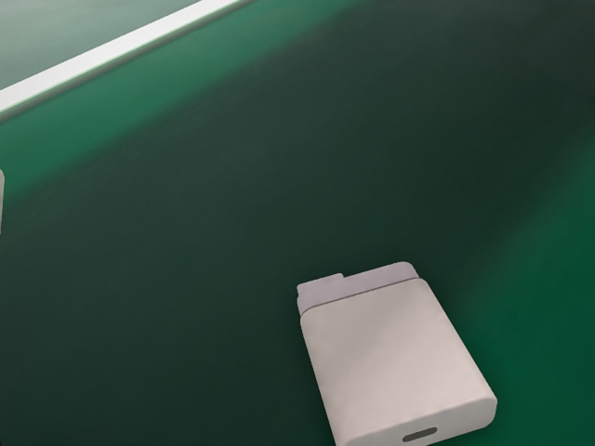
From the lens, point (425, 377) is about 12.5 centimetres away.
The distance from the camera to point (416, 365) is 12.8 centimetres.
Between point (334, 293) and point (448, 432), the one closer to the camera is point (448, 432).
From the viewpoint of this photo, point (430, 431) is 12.3 centimetres away.
